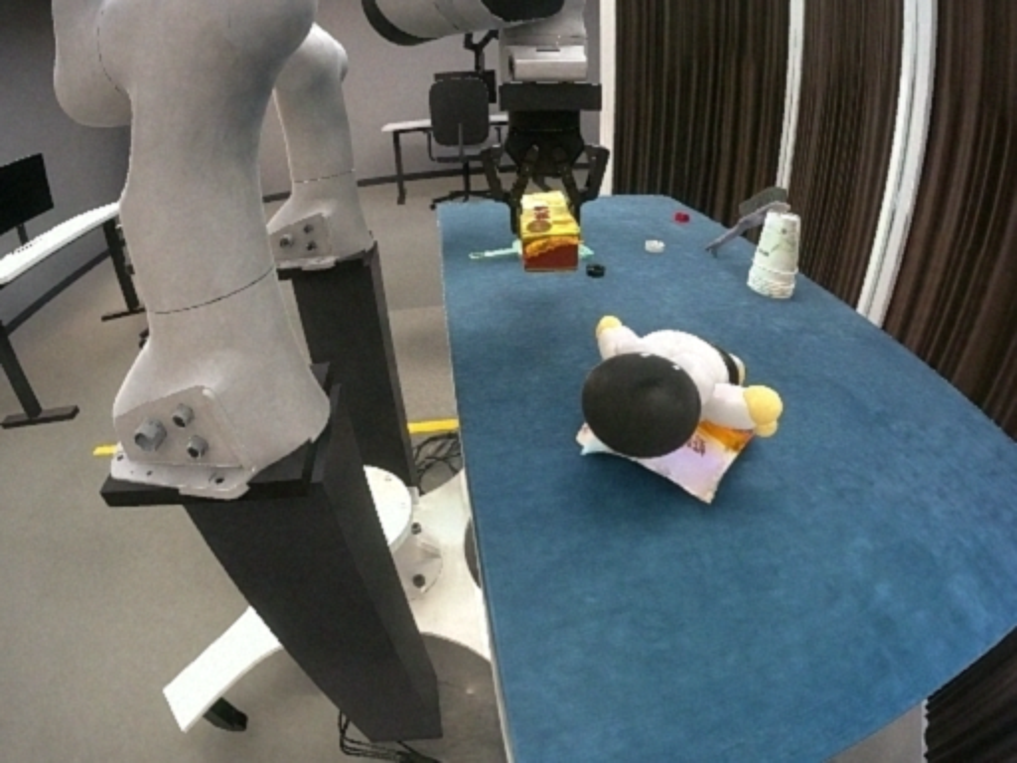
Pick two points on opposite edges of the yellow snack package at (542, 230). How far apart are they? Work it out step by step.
Physical size ≈ 5.6 cm
Endpoints: (520, 230), (579, 230)
Size in the image = 579 − 520 = 59 px
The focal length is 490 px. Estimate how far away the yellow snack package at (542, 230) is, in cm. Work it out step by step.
Distance from the camera = focal length × physical size ÷ size in the image = 490 × 5.6 ÷ 59 = 46.5 cm
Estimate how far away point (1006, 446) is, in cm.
33.4
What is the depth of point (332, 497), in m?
0.388
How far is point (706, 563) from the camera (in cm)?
28.6
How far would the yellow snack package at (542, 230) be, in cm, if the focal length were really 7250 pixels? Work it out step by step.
Distance from the camera = focal length × physical size ÷ size in the image = 7250 × 5.6 ÷ 59 = 688.1 cm
